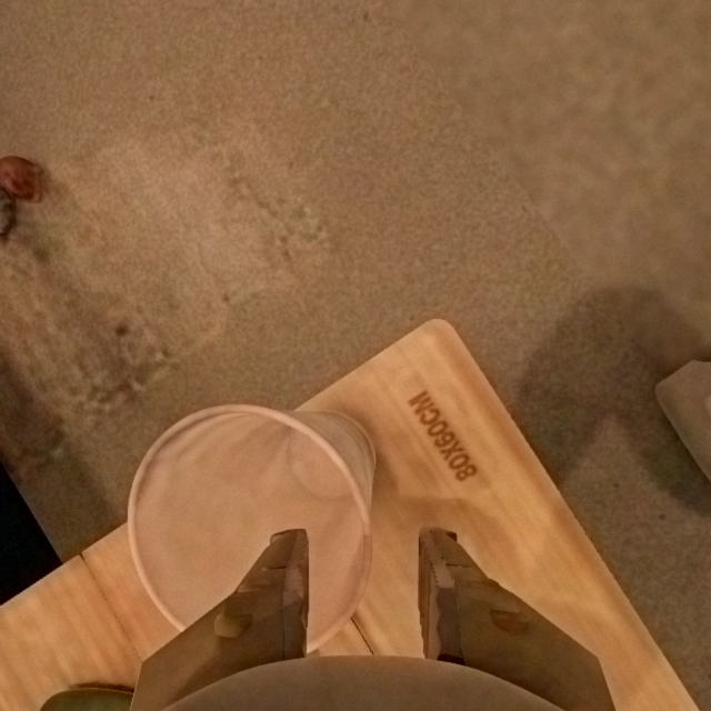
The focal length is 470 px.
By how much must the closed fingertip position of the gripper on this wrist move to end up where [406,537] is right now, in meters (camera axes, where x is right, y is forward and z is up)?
(0.027, 0.107, -0.036)

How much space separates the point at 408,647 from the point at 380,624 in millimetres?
20

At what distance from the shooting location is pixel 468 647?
0.079m

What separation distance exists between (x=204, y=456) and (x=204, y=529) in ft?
0.110

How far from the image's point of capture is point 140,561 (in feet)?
0.568

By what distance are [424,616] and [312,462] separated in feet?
0.499

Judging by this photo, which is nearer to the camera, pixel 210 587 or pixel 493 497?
pixel 210 587

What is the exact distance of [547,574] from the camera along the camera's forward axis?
25.9cm

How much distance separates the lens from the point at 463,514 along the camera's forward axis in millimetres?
267

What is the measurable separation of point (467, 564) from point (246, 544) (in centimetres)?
12.9

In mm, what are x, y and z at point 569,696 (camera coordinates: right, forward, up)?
(34, 75, -55)

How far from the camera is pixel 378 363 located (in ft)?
0.893

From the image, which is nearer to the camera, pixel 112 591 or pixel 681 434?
pixel 112 591

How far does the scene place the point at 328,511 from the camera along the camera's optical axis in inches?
10.37

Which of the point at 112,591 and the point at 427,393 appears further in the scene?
the point at 112,591

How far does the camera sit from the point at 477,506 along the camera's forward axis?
26.5 cm

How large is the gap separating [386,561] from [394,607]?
0.092 feet

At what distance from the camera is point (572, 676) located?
0.257 ft

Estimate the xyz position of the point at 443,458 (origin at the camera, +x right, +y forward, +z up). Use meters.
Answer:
(0.051, 0.267, -0.059)

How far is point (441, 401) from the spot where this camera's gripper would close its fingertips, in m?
0.117

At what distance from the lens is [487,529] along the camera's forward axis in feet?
0.868

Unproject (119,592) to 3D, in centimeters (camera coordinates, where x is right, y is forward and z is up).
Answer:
(-16.3, 32.1, -16.3)

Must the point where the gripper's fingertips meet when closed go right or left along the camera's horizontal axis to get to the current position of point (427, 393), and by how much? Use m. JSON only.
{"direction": "right", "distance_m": 0.038}

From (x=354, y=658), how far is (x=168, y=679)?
0.127 feet

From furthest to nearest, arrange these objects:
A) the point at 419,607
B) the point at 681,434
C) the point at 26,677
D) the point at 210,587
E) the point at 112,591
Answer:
the point at 681,434 → the point at 26,677 → the point at 112,591 → the point at 210,587 → the point at 419,607

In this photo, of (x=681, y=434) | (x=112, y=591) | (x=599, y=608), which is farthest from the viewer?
(x=681, y=434)

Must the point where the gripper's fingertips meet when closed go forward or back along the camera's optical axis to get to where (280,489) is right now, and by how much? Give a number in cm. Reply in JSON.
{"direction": "forward", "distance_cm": 9.6}
